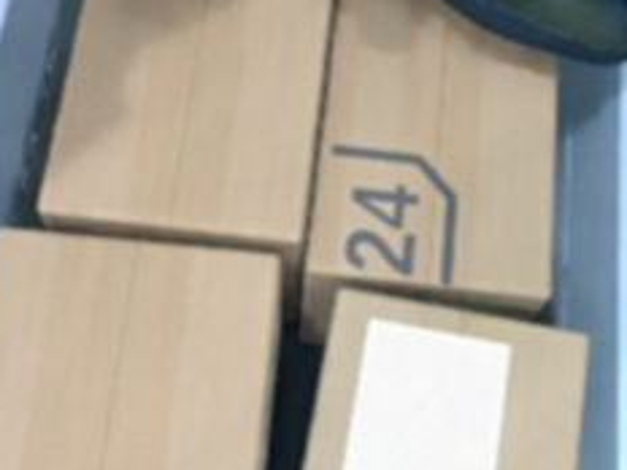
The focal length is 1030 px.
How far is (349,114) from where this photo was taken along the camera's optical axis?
2.058ft

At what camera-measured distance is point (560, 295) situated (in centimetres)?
70.0

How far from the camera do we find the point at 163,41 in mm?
631

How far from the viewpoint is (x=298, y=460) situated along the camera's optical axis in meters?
0.721

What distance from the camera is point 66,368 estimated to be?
56.6 cm

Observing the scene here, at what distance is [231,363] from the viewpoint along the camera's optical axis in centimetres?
57.0

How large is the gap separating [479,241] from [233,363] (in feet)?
0.523

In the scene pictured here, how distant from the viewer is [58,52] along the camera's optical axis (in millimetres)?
750

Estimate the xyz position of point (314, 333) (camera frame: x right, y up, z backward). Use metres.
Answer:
(0.001, -0.069, -0.719)

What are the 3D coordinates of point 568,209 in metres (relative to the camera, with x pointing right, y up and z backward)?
(0.177, 0.018, -0.711)

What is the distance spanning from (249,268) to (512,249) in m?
0.153

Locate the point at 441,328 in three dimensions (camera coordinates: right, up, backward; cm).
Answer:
(7.2, -5.3, -58.1)

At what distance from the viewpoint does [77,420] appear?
55.6 centimetres

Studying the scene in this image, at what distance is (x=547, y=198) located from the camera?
2.010 ft
